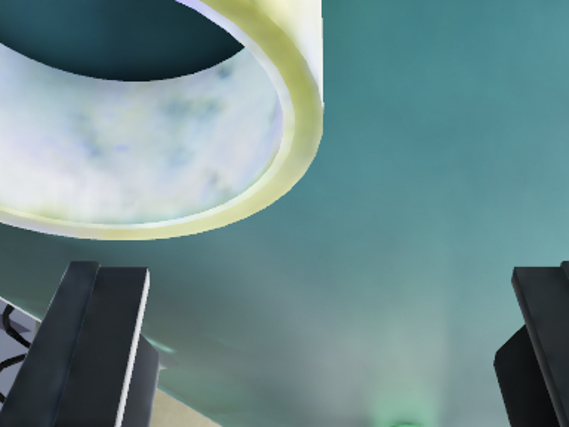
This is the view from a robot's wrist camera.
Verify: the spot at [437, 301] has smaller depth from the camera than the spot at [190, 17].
no
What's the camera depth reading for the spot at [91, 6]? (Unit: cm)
18.4 cm
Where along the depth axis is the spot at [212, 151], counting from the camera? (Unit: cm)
18.6 cm
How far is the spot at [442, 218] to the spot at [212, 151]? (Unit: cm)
10.3 cm
